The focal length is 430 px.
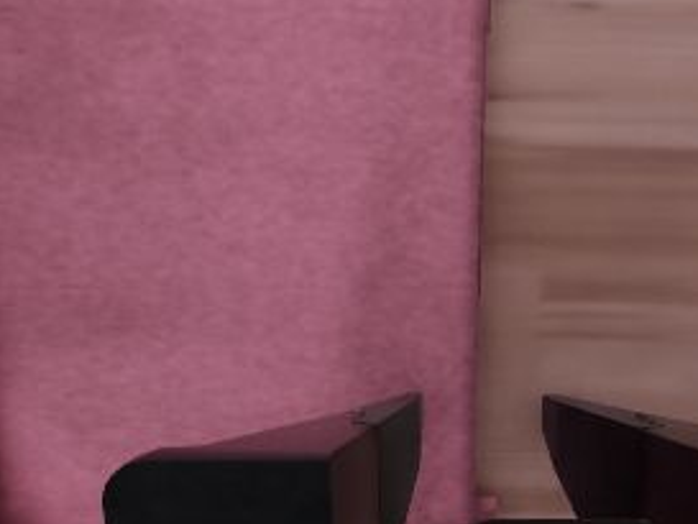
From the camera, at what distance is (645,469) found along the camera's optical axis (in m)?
0.06

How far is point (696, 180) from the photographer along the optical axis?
0.11 meters

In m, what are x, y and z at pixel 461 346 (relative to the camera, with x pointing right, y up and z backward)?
(0.036, -0.026, -0.126)

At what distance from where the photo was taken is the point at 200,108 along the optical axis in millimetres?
132

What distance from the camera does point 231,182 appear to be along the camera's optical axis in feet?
0.44

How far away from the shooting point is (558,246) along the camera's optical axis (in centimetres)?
12.0

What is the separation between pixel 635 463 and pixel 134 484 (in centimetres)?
7.4

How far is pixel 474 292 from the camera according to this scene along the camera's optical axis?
0.404ft

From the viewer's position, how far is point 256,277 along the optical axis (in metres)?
0.14

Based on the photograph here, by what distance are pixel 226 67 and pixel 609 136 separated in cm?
10.8

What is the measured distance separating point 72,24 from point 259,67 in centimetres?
4.9

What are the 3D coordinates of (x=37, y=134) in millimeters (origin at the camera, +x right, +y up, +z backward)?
(-80, 35, -143)

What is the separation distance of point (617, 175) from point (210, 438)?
0.15 metres

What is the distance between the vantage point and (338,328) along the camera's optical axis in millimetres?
134

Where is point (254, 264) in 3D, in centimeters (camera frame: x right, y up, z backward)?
(-2.3, -0.1, -13.6)

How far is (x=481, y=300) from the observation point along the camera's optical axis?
0.13 metres
